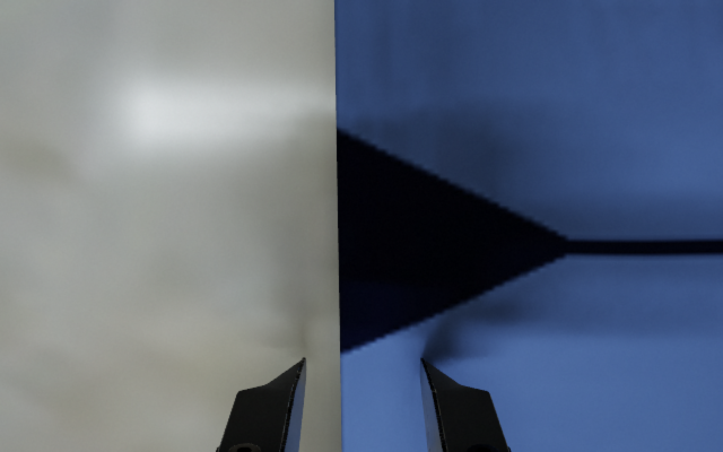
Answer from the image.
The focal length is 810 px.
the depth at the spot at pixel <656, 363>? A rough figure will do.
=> 0.20 m
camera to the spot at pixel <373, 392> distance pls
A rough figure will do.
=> 0.21 m
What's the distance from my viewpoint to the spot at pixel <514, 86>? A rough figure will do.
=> 0.18 m
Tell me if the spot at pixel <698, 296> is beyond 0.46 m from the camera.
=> no
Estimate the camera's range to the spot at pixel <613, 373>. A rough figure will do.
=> 0.20 m
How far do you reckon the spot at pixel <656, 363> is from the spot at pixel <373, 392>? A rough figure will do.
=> 0.07 m
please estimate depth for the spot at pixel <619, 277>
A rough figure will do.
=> 0.19 m
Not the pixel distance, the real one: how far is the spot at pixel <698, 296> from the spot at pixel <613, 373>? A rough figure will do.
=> 0.03 m
